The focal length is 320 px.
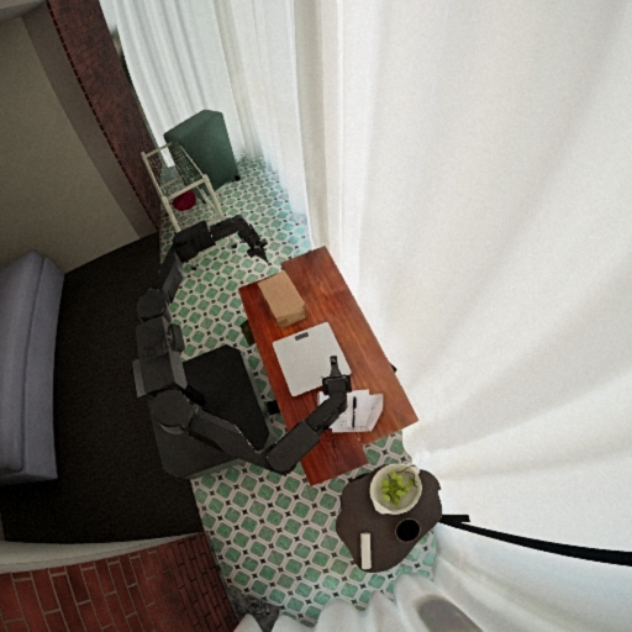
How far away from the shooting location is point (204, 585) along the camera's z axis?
1.090m

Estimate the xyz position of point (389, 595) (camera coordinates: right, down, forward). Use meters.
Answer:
(0.386, 1.471, 1.195)

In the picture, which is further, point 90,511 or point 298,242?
point 298,242

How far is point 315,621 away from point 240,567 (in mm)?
514

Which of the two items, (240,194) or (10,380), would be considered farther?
(240,194)

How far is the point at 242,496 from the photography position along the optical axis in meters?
1.515

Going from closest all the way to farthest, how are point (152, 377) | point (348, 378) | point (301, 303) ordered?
1. point (152, 377)
2. point (348, 378)
3. point (301, 303)

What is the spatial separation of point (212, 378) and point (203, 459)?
0.433 meters

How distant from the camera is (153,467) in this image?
1.593m

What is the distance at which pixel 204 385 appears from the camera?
5.216 feet

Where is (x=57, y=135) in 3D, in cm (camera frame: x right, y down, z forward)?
(-177.1, -123.9, 142.6)

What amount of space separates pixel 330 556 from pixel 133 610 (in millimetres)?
1036

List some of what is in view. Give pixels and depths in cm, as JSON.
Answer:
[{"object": "brown cup", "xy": [405, 533], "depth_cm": 83.3}, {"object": "brown cardboard box", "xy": [280, 291], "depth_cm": 139.5}]

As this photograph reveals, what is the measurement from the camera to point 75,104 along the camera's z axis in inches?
52.42

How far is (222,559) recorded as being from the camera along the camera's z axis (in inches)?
52.49

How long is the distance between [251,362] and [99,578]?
1449mm

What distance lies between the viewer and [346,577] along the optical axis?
1271 millimetres

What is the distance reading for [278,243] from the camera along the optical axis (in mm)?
2344
